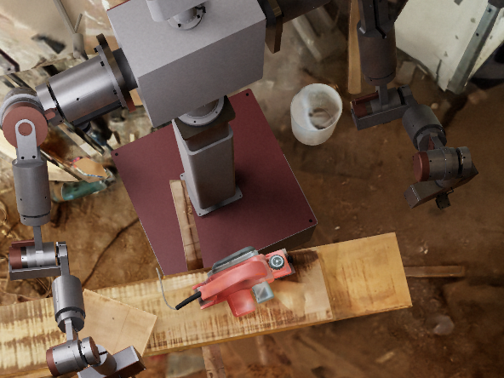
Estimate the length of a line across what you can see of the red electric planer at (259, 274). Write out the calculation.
Actual size ~ 27.9 cm
Opposite edges: (199, 304), (292, 258)
Size in pixels = sqrt((292 - 199)**2 + (304 - 258)**2) = 104 px
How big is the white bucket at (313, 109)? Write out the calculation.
Actual size ~ 24.1 cm
Opposite edges: (316, 83), (316, 144)
Size in pixels = 144 - 83 = 61 px
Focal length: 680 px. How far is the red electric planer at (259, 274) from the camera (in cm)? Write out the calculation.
Distance = focal length * actual size / size in pixels = 680 * 27.9 / 104 = 182.4 cm
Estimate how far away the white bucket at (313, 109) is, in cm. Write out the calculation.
Distance = focal length * actual size / size in pixels = 680 * 24.1 / 61 = 268.7 cm
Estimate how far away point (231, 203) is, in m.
2.46
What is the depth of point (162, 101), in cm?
150.0
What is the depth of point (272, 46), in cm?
148.8
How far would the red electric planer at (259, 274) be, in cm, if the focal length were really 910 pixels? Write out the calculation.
Distance = focal length * actual size / size in pixels = 910 * 27.9 / 104 = 244.1 cm
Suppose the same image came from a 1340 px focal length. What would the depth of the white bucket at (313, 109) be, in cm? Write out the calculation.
Distance = focal length * actual size / size in pixels = 1340 * 24.1 / 61 = 529.4 cm
